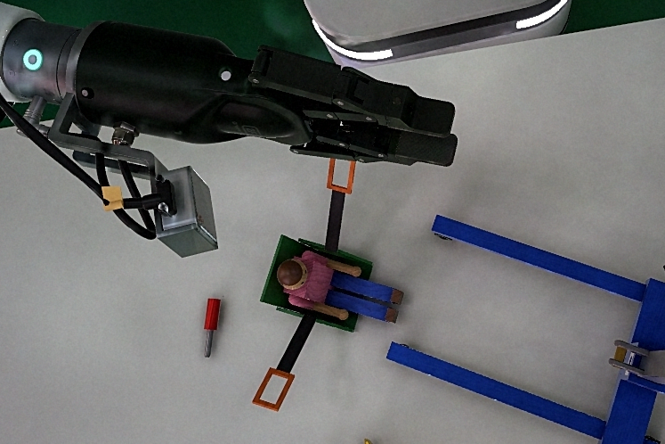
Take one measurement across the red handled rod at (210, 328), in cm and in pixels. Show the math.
True span ≈ 5.6 cm
Endpoints: (207, 357), (214, 298)
Span in pixels = √((214 − 207)² + (357 − 298)²) = 59 px
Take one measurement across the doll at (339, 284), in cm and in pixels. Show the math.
True span ≈ 5.0 cm
Endpoints: (330, 315), (346, 264)
Span in pixels = √((346 − 330)² + (315 − 264)²) = 53 px
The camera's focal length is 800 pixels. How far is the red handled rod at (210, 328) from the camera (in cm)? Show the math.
Depth = focal length × true span / span in pixels = 800 × 5.6 / 59 = 75.9 cm
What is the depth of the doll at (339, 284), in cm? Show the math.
Depth = focal length × true span / span in pixels = 800 × 5.0 / 53 = 75.5 cm
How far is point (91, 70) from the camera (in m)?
0.52
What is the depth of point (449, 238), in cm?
77.0
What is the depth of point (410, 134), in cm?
53.7
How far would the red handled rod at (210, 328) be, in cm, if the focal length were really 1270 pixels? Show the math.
Depth = focal length × true span / span in pixels = 1270 × 5.6 / 59 = 120.5 cm
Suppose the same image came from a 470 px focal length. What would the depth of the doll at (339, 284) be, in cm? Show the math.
Depth = focal length × true span / span in pixels = 470 × 5.0 / 53 = 44.3 cm
